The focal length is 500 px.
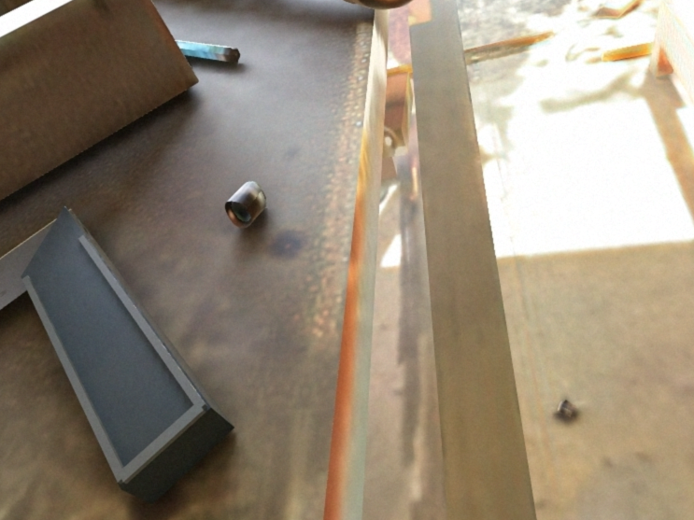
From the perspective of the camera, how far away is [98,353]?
0.448 ft

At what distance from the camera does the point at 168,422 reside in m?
0.116

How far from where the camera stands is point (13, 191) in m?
0.229

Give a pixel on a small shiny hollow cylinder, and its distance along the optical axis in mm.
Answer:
(238, 204), 176 mm

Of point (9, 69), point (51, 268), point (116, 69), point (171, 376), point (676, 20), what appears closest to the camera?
point (171, 376)

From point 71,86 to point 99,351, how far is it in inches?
5.65

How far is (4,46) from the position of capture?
0.204m

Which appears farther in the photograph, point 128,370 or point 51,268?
point 51,268

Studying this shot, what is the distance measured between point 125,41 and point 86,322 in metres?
0.143

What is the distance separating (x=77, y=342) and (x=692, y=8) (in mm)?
1384

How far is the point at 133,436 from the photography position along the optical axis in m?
0.116

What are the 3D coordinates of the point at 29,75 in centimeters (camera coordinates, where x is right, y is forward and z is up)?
(-13.4, 21.3, 7.8)

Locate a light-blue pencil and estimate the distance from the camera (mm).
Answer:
(211, 53), 268 mm

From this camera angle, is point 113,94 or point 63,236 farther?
point 113,94

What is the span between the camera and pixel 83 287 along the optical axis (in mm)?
157

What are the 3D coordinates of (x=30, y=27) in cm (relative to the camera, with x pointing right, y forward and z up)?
(-12.9, 20.6, 9.5)

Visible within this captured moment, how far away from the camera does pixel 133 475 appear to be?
4.29 inches

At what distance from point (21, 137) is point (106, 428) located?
162mm

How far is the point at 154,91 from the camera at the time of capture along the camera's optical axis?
242 mm

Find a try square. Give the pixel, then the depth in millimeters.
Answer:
(108,324), 143 millimeters
